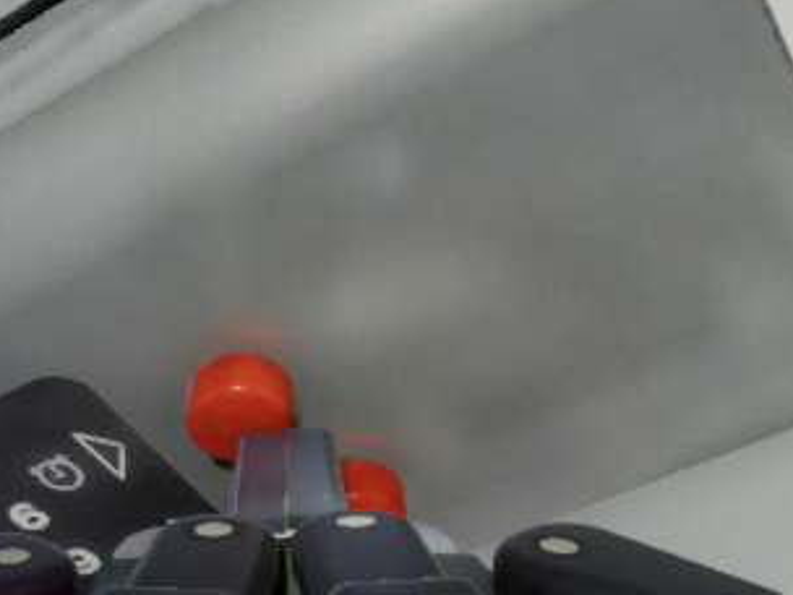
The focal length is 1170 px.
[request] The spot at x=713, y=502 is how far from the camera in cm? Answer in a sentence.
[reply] The spot at x=713, y=502 has a depth from the camera of 16.8 centimetres.
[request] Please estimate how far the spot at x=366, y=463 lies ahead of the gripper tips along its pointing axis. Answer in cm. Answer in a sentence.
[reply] The forward offset of the spot at x=366, y=463 from the gripper's fingertips along the tool axis is 1.1 centimetres.
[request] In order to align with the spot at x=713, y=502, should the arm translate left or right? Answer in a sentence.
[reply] Relative to the gripper, the spot at x=713, y=502 is on the right.
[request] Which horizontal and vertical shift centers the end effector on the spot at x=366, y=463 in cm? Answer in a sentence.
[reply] Lining up the fingers on the spot at x=366, y=463 means moving them 1.2 centimetres to the right and 0.3 centimetres up.
